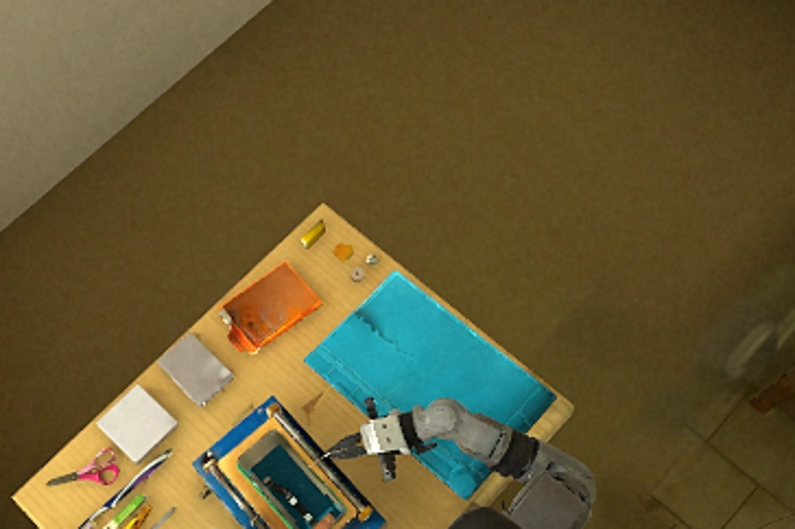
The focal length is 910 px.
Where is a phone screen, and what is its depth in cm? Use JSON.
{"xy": [306, 512], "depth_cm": 128.9}
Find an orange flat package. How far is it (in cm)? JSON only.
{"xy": [280, 311], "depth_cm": 152.4}
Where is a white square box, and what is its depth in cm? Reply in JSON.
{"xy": [151, 427], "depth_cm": 145.6}
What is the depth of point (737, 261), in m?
2.336
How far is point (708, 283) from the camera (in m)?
2.318
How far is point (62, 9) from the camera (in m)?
2.132
